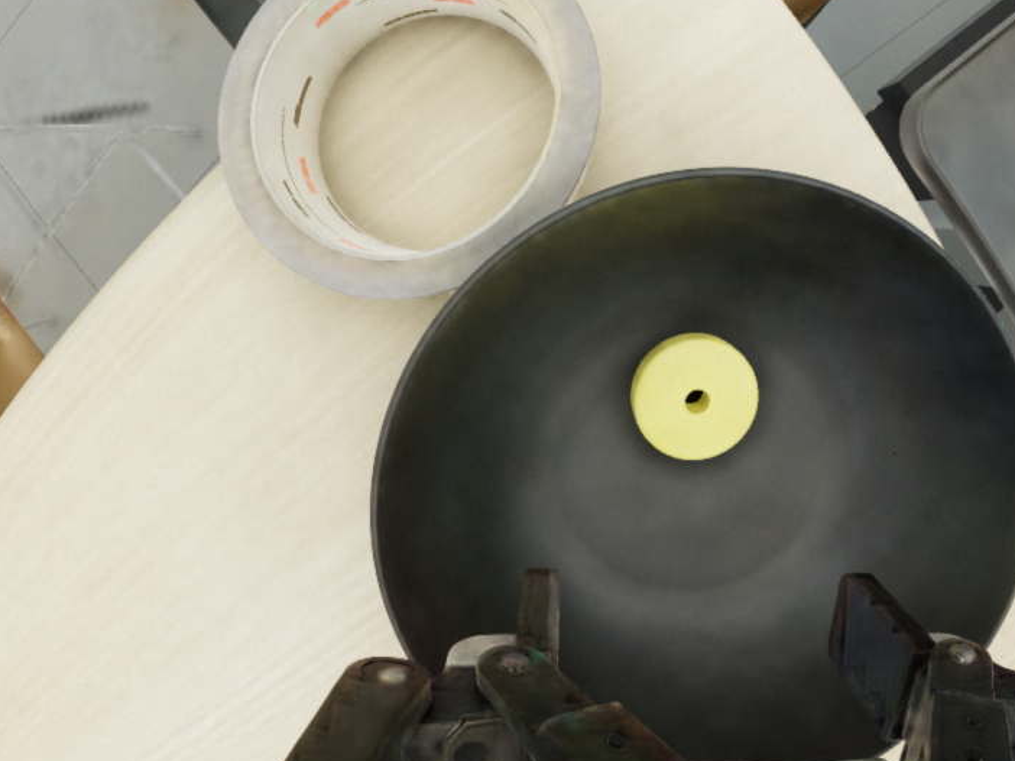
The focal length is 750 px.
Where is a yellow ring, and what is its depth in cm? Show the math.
Position in the image: (723, 407)
Edges: (649, 441), (738, 351)
Size in pixels = sqrt((738 - 649)^2 + (441 - 351)^2) = 127 px
Physical size ≈ 3.7 cm
Depth = focal length * physical size / size in pixels = 750 * 3.7 / 127 = 21.9 cm
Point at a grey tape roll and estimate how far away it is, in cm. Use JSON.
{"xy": [294, 211], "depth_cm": 16.8}
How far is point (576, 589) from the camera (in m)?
0.241
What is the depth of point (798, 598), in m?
0.241
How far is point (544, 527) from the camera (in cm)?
23.6
